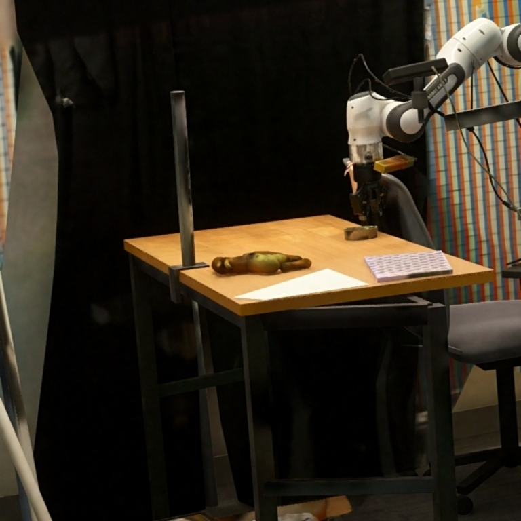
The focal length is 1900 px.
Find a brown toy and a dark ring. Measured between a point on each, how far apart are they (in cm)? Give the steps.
Brown toy: at (264, 264), depth: about 449.9 cm
Dark ring: at (367, 235), depth: about 491.6 cm
Offset in the image plane: about 27.7 cm
Depth offset = 491.6 - 449.9 = 41.7 cm
Straight-line distance = sqrt(offset in the image plane^2 + depth offset^2) = sqrt(27.7^2 + 41.7^2) = 50.1 cm
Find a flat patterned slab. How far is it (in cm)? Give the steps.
Pixel: (431, 265)
Edge pixels: (369, 269), (449, 263)
Span in the image = sqrt((449 - 369)^2 + (269 - 263)^2) = 80 px
Physical span: about 18.4 cm
Distance = focal length * physical span / span in the image = 1900 * 18.4 / 80 = 437.0 cm
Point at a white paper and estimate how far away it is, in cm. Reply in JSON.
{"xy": [290, 287], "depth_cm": 429.3}
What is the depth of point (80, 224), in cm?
536.5
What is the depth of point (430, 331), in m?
4.157
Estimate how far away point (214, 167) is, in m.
5.587
